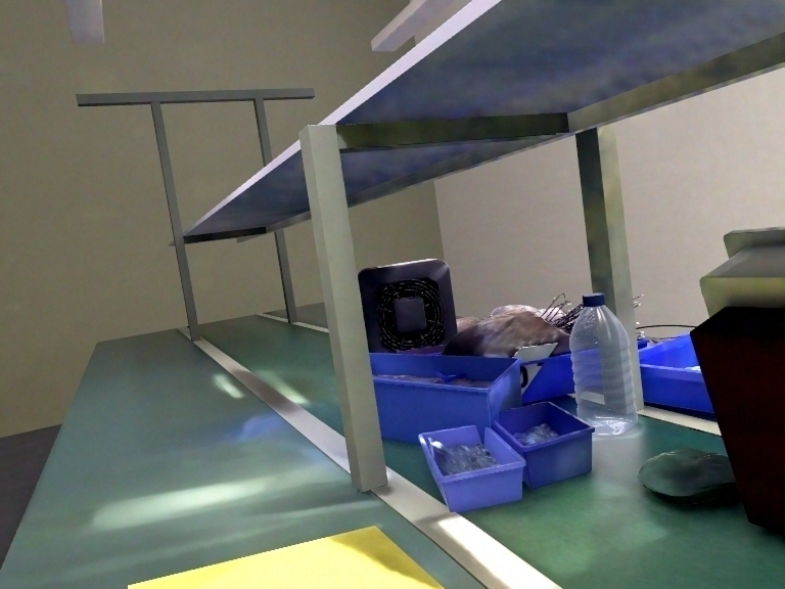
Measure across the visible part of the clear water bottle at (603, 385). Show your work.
Actual span ≈ 17.6 cm
Edge pixels: (595, 306), (609, 434)
Span in pixels = √((609 - 595)² + (434 - 306)²) = 129 px
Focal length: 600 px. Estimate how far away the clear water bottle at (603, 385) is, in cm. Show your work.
Distance = focal length · actual span / span in pixels = 600 · 17.6 / 129 = 81.9 cm
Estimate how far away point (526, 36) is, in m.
0.488
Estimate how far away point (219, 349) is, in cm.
225.7
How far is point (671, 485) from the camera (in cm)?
60.6
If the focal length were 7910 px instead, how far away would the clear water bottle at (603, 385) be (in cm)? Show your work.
Distance = focal length · actual span / span in pixels = 7910 · 17.6 / 129 = 1079.2 cm
